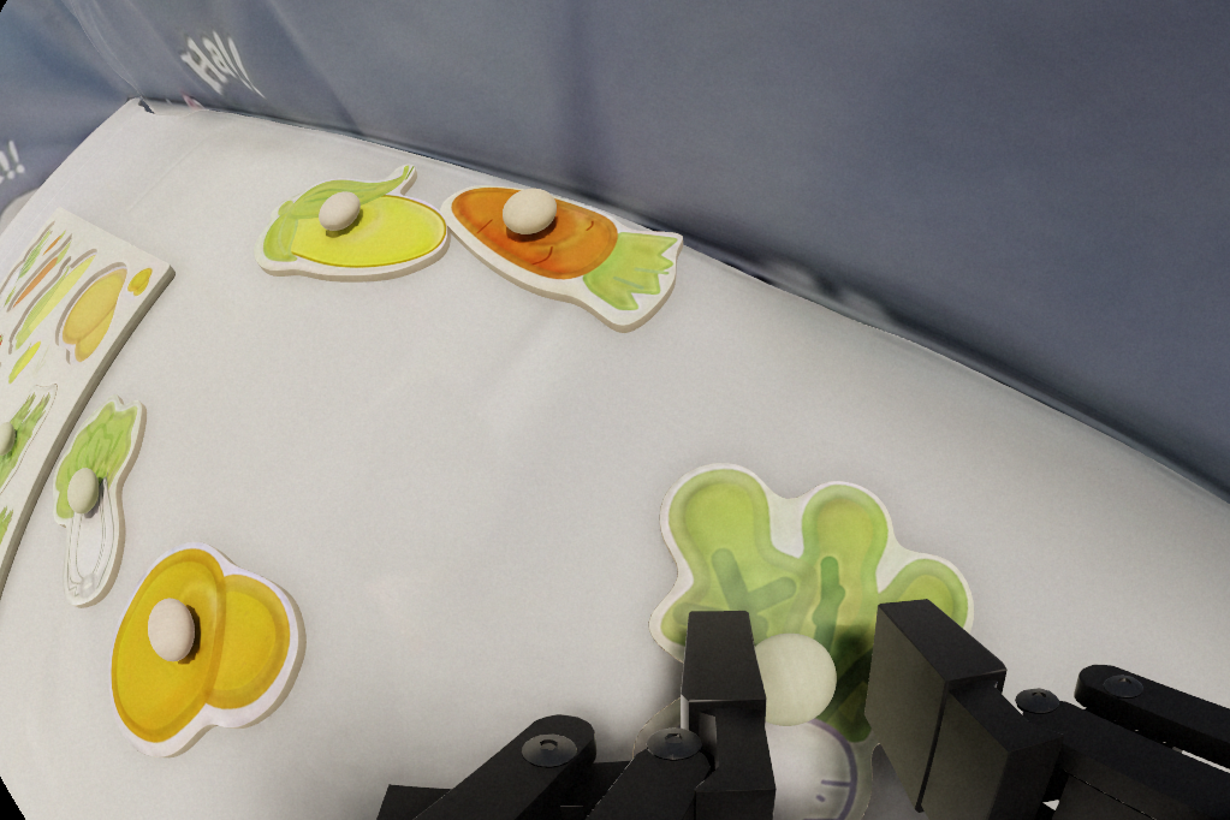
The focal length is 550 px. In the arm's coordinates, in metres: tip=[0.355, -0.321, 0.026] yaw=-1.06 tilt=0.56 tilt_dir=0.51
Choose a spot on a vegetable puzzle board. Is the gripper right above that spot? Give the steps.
Vegetable puzzle board: at (91, 298)
Going straight down, the gripper lands at: (803, 674)
Offset right in the picture: about -0.271 m
Offset up in the picture: about 0.098 m
Picture right, in the arm's axes = (cos(yaw), sin(yaw)) = (cos(-1.06), sin(-1.06)) = (0.489, -0.872)
Picture up, in the arm's axes = (-sin(yaw), cos(yaw)) = (0.872, 0.489)
Move = offset right * picture right + offset up * picture up = -0.271 * (0.489, -0.872) + 0.098 * (0.872, 0.489) = (-0.047, 0.284) m
Goal = tip + move = (0.355, -0.321) + (-0.047, 0.284) = (0.308, -0.037) m
Length of the move = sqrt((-0.047)^2 + 0.284^2) = 0.288 m
Lined up (within 0.02 m)? 0.288 >= 0.02, so no
